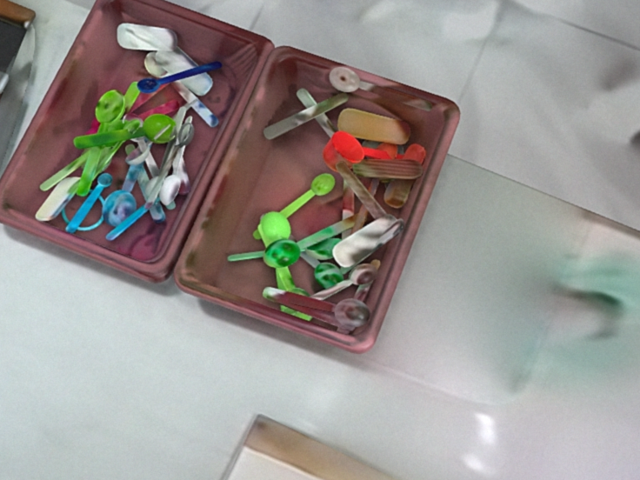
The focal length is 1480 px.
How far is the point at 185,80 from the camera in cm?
182.3

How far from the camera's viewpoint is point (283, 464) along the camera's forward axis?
1659 mm

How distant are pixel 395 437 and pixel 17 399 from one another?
0.43 meters

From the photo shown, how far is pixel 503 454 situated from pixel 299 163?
42.4 cm

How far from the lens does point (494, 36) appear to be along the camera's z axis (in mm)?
2709

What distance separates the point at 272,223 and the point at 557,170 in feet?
3.26

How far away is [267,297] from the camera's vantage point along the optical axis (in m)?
1.67

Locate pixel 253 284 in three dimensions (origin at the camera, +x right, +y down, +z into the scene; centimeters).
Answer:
(-7.8, 5.2, 173.7)

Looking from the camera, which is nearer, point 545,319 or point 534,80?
point 545,319

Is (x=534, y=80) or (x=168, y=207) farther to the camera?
(x=534, y=80)

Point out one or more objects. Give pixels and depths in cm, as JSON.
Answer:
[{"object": "maroon utensil basket", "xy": [310, 125], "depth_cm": 181.5}]

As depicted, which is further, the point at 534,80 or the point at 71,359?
the point at 534,80

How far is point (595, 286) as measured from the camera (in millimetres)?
1744

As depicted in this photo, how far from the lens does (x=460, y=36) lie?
2708 mm

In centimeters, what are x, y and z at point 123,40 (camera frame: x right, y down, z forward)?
(-24.3, -24.6, 182.6)

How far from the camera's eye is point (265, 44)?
5.808 ft

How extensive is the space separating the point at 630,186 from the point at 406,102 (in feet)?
3.21

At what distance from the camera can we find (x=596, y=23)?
272.1cm
